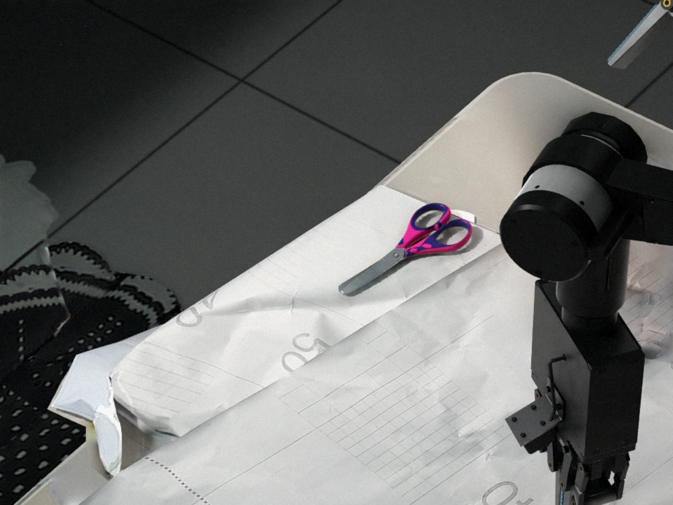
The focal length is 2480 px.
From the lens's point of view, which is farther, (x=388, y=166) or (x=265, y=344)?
(x=388, y=166)

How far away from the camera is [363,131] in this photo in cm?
340.5

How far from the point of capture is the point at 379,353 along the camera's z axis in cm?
197.2

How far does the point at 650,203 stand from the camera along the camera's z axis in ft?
4.962

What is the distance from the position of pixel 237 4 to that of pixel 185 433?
1774 mm

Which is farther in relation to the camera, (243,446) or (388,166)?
(388,166)

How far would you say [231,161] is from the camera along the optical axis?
338.2cm

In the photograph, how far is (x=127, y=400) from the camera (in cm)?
195.7

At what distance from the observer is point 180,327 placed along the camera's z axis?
2.008m

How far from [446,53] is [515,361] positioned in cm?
158.6

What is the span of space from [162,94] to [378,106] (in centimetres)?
30.7

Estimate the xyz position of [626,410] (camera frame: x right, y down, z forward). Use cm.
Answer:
(19.6, 10.7, 167.8)

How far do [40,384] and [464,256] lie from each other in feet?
3.832

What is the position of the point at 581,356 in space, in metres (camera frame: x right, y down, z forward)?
(0.163, 0.069, 1.647)

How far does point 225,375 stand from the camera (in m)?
1.971

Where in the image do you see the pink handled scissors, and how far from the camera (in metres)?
(379, 268), 2.042 metres

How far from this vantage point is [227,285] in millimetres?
2039

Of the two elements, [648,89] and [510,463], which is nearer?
[510,463]
